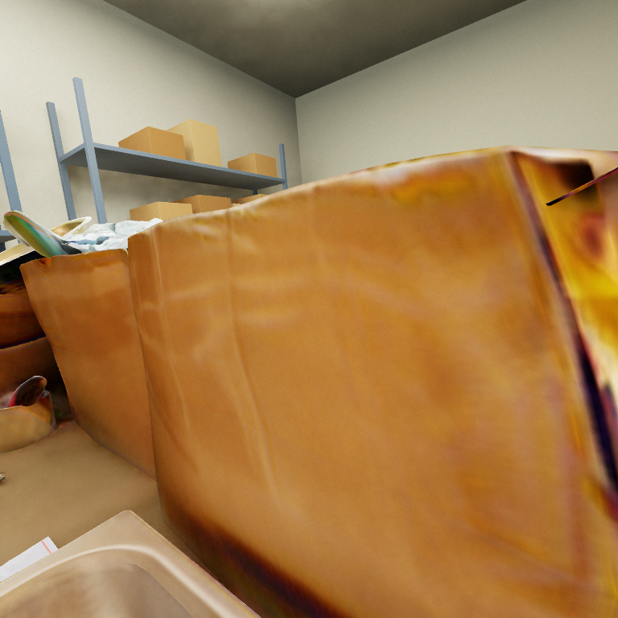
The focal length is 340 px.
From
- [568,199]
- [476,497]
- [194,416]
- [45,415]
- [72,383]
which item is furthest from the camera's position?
[45,415]

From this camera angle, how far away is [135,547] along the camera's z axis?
198mm

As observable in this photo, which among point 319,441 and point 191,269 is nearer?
point 319,441

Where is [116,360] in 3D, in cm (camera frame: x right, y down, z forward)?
(-19.7, 5.3, 34.4)

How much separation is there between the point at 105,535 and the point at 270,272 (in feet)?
0.659

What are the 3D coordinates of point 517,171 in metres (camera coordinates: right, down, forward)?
(0.053, -0.035, 0.086)

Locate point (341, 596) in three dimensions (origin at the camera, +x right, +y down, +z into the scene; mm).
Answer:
(15, 132, 155)

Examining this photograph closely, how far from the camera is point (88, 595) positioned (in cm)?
18.9

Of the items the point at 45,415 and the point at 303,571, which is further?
the point at 45,415

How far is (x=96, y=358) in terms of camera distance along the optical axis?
1.188 feet

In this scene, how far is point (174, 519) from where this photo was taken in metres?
0.283

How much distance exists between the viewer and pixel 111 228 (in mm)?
434

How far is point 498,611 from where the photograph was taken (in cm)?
11.4

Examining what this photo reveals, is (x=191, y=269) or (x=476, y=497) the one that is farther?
(x=191, y=269)

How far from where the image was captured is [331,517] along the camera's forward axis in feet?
0.483

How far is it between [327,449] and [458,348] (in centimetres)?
7.1

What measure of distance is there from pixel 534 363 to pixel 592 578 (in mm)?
72

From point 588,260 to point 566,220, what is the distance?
1.2cm

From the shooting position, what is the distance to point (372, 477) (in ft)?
0.435

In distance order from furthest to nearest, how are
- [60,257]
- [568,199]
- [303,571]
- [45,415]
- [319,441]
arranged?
[45,415] > [60,257] > [303,571] > [319,441] > [568,199]

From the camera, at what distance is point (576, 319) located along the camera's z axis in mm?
89

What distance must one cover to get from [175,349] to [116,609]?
0.149 metres

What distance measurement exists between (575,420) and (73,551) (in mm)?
259
